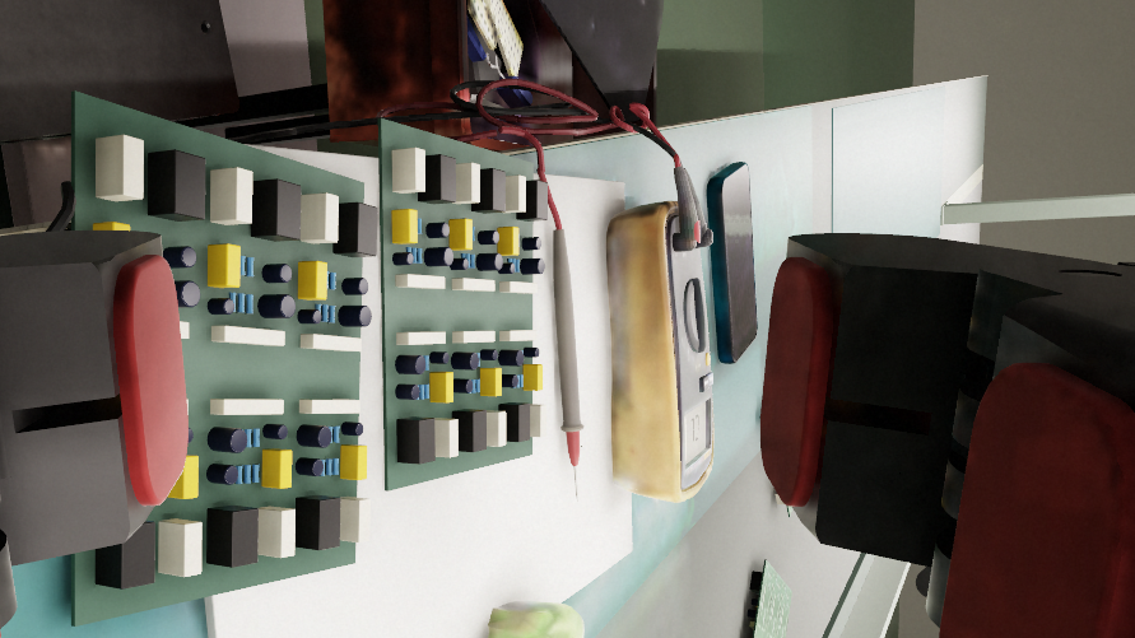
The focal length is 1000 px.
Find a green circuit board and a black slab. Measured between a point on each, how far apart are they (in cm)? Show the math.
Green circuit board: at (478, 242), depth ≈ 45.4 cm
Black slab: at (722, 215), depth ≈ 74.7 cm
Offset across the image ≈ 20.1 cm
Depth offset = 74.7 - 45.4 = 29.3 cm
Distance = sqrt(offset across the image^2 + depth offset^2) = sqrt(20.1^2 + 29.3^2) = 35.5 cm
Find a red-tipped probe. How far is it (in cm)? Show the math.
Position in the image: (567, 310)
Edge pixels: (562, 229), (576, 497)
Size in pixels = sqrt((576 - 562)^2 + (497 - 229)^2) = 268 px
Real size ≈ 14.6 cm
Depth = focal length * real size / size in pixels = 1000 * 14.6 / 268 = 54.5 cm
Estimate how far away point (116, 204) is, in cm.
28.1
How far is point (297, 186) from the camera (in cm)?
32.8
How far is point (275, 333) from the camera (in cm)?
33.2
